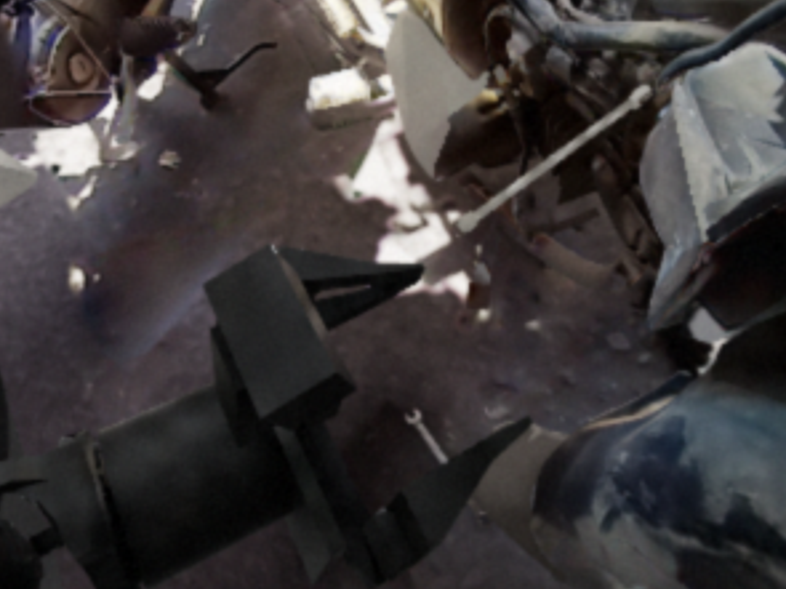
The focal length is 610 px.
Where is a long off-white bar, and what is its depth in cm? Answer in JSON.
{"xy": [464, 222], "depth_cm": 37.4}
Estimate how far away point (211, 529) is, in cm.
20.3
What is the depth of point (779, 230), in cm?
19.1
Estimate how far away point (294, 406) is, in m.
0.155
